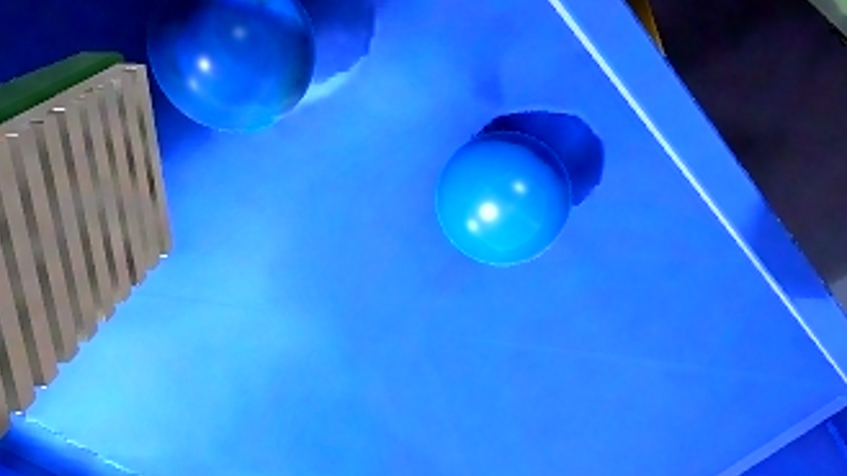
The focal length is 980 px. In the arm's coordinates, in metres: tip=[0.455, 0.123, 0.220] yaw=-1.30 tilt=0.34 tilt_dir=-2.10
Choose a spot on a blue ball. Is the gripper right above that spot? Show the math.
Blue ball: at (495, 204)
Where the gripper would land: above the picture
Offset right in the picture ≈ 0.039 m
Offset up in the picture ≈ -0.179 m
Picture right, in the arm's axes = (cos(yaw), sin(yaw)) = (cos(-1.30), sin(-1.30)) = (0.267, -0.964)
Picture up, in the arm's axes = (-sin(yaw), cos(yaw)) = (0.964, 0.267)
Move = offset right × picture right + offset up × picture up = 0.039 × (0.267, -0.964) + (-0.179) × (0.964, 0.267) = (-0.162, -0.085) m
New position = tip + move = (0.455, 0.123) + (-0.162, -0.085) = (0.293, 0.038) m
Length of the move = √((-0.162)² + (-0.085)²) = 0.183 m
Lined up (within 0.02 m)? 0.183 ≥ 0.02, so no
